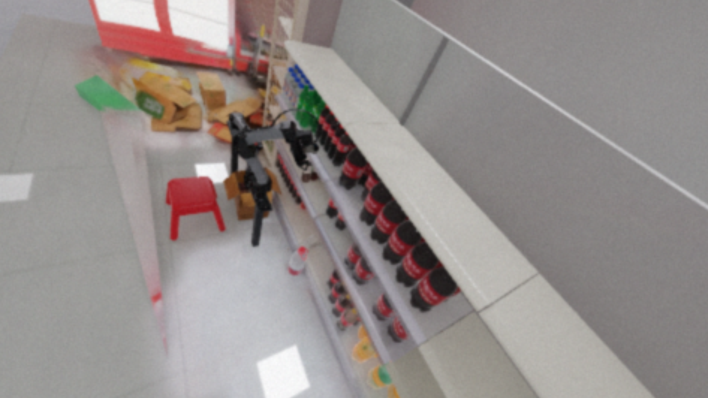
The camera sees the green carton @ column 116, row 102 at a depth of 2.3 m.
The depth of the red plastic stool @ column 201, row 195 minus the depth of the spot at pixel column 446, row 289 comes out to 0.8 m.
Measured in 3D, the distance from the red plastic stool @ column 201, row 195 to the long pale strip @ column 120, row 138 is 1.0 m.
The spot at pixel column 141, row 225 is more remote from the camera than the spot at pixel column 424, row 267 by 0.7 m.
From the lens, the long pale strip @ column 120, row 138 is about 2.1 m away.
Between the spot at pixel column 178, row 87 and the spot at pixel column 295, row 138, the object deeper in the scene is the spot at pixel column 178, row 87.
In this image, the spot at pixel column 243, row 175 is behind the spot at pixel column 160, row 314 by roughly 0.6 m.
